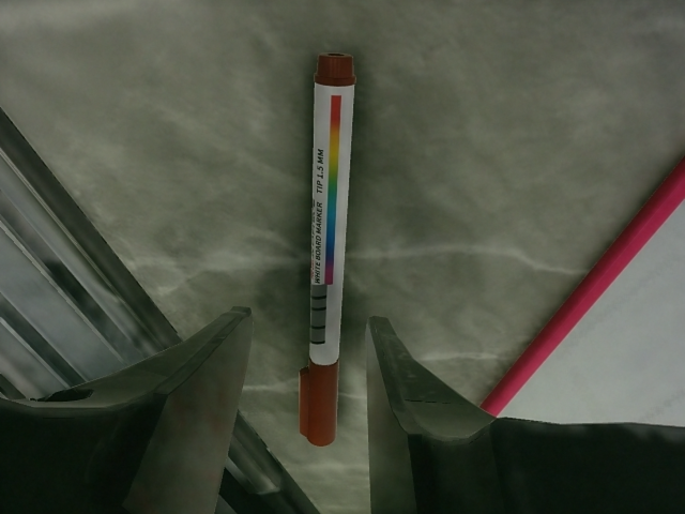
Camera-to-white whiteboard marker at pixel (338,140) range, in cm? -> 12.4 cm
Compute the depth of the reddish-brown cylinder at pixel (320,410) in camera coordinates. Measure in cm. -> 17.4 cm
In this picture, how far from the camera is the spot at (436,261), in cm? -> 15.3 cm
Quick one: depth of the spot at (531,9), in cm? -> 11.6 cm
